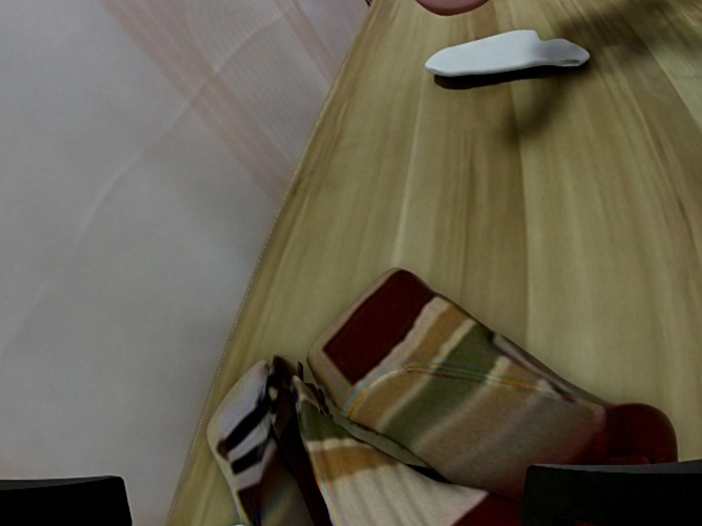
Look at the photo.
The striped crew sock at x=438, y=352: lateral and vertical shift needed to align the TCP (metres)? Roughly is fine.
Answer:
0.06 m right, then 0.01 m up.
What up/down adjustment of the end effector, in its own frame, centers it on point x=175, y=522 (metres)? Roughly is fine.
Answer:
0.12 m down.
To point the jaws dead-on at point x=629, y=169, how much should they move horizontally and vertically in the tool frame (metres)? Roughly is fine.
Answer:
0.19 m right, then 0.11 m up.
